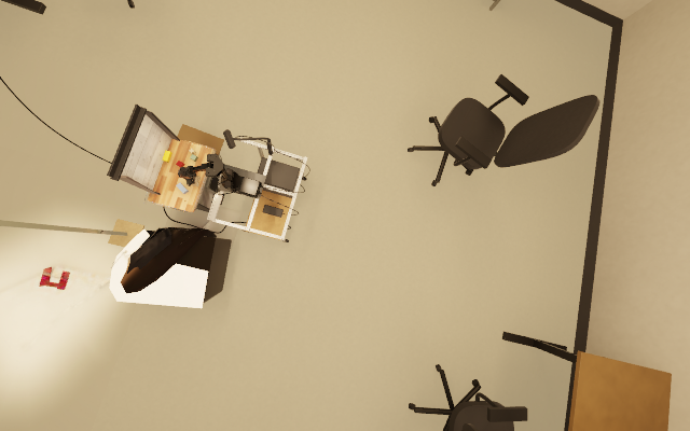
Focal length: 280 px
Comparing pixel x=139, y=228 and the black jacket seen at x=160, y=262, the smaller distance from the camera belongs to the black jacket seen at x=160, y=262.
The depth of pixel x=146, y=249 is 1.6 m.
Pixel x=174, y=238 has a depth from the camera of 1.6 m.
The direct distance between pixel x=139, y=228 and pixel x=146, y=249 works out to 0.6 m.
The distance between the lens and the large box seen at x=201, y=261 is 1.7 m.
